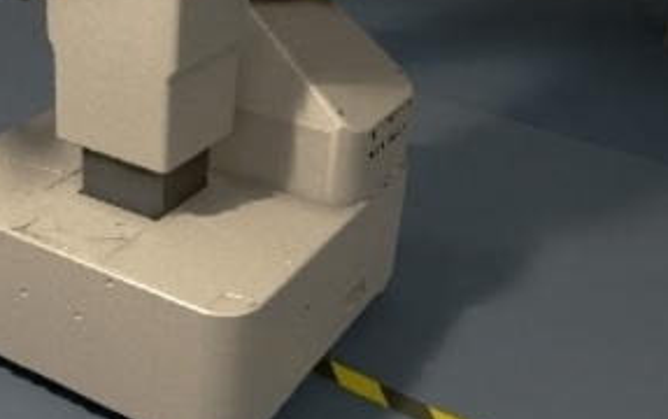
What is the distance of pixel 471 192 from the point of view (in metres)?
1.831

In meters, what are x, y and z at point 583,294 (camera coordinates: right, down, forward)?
(0.380, 0.129, 1.566)

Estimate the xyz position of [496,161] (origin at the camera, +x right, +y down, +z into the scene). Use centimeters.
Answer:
(31.6, -9.6, 195.8)

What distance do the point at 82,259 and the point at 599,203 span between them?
110.0 cm

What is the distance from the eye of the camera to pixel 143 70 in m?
1.041

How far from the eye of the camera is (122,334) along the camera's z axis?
106.3 cm

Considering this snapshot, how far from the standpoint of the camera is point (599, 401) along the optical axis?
134.0 cm

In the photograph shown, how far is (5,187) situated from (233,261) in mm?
320

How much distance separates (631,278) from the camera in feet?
5.333

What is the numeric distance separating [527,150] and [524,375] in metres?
0.751

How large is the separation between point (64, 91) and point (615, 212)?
1.095m

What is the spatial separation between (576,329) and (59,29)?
2.841 ft

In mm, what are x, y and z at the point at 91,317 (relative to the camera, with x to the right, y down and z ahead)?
(-273, 122, 1075)

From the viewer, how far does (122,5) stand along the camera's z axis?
101.7cm

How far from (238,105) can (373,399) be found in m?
0.417

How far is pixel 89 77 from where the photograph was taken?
107.8cm

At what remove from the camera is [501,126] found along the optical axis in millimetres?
2114

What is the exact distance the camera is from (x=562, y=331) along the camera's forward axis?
4.823 ft
